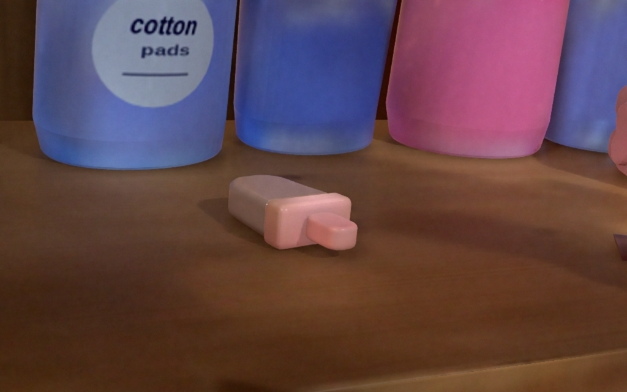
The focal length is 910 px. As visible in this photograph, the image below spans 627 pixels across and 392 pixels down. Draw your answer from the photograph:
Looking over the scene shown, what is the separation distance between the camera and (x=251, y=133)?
478mm

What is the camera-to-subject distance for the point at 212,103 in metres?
0.436

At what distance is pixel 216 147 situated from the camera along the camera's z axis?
1.487ft

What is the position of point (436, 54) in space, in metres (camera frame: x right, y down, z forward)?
(0.067, -0.077, 0.492)

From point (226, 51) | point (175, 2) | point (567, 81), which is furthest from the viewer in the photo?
point (567, 81)

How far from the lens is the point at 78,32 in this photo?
398 mm

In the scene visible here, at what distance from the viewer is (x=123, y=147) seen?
413 mm

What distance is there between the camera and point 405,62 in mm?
508

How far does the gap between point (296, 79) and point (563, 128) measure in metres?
0.187

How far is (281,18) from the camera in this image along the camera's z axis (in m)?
0.457

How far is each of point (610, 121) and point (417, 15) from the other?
0.137 m

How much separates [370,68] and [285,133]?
2.28 inches

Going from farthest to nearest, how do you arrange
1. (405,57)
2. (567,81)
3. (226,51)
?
(567,81) → (405,57) → (226,51)

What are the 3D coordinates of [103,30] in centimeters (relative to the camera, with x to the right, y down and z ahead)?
(-9.2, -7.2, 39.6)

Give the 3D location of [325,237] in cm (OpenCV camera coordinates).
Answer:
(0.4, 1.5, 32.6)

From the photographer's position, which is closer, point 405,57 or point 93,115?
point 93,115

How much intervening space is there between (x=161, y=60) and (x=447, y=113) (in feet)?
0.552

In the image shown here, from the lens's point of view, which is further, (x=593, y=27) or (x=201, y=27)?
(x=593, y=27)

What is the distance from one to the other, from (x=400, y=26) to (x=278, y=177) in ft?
0.595

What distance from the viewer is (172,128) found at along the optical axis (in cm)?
42.1

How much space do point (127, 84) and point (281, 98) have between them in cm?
8.9

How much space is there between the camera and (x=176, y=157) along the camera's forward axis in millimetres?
428

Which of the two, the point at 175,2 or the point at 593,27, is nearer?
the point at 175,2
